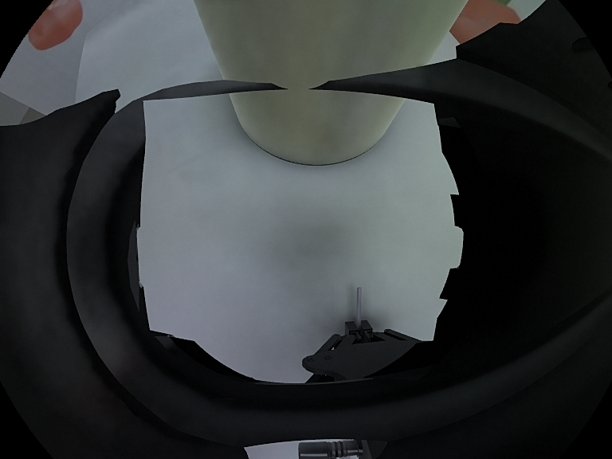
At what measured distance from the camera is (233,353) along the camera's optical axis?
19.9cm

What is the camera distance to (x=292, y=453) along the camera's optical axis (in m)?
0.193

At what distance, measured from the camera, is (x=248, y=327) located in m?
0.201

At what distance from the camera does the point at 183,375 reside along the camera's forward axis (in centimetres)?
1.5

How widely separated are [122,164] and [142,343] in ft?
0.048

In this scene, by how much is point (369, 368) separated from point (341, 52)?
0.496ft

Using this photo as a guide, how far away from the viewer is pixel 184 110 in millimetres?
209

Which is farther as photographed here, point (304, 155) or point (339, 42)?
point (304, 155)

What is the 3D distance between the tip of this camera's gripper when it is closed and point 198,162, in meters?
0.214

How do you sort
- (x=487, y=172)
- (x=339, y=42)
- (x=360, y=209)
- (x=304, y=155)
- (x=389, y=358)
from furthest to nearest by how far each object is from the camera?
(x=360, y=209) > (x=304, y=155) > (x=389, y=358) > (x=339, y=42) > (x=487, y=172)

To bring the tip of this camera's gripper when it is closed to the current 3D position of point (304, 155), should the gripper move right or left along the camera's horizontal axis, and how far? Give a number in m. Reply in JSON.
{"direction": "left", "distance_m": 0.045}

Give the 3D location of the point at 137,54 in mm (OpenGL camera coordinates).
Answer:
(-249, 259, -214)

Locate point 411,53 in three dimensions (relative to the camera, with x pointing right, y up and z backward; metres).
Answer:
(0.047, 0.078, -0.076)

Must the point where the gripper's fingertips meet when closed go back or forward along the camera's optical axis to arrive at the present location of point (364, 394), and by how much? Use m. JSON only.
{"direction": "back", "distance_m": 0.177}

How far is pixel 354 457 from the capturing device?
19.3 cm

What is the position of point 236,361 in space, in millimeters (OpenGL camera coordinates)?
(-68, -130, -199)

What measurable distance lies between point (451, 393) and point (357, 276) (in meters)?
0.195

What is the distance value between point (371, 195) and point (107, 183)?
208mm

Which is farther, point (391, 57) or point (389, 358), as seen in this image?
point (389, 358)

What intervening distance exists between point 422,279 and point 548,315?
8.42 inches

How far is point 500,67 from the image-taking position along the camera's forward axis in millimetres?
10

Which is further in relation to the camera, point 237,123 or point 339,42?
point 237,123

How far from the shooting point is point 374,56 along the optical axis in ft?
0.247

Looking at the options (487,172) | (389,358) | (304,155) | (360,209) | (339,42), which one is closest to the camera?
(487,172)

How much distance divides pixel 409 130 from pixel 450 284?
241 mm

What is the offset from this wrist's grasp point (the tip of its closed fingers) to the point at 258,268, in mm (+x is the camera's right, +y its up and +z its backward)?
(-85, 53, -11)

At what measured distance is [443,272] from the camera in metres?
0.203
